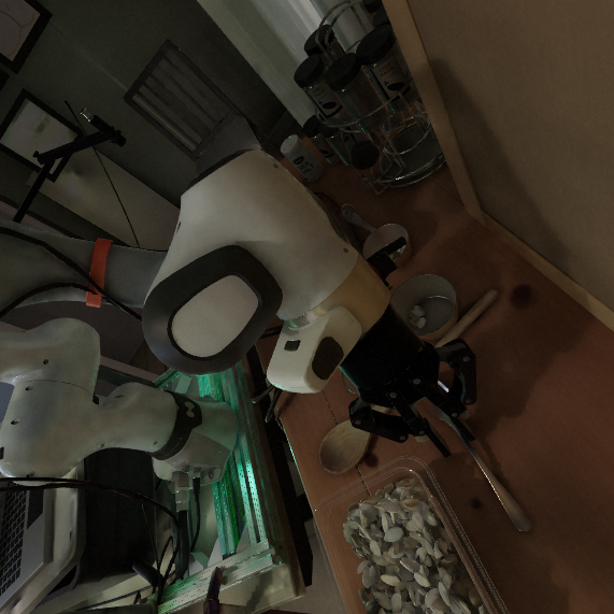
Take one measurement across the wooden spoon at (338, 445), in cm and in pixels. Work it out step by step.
Physical size ≈ 5.6 cm
Endpoints: (324, 436), (360, 459)
Size in the image = √((360 − 324)² + (459 − 436)²) = 43 px
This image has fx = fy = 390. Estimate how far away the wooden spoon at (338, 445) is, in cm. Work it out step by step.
Distance from the camera = focal length × physical size ÷ size in the image = 390 × 5.6 ÷ 43 = 50.8 cm
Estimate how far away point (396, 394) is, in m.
0.367
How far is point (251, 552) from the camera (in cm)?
65.4
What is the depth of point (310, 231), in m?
0.292
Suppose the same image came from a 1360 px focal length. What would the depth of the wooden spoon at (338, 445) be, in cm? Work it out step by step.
Distance from the camera = focal length × physical size ÷ size in the image = 1360 × 5.6 ÷ 43 = 177.1 cm
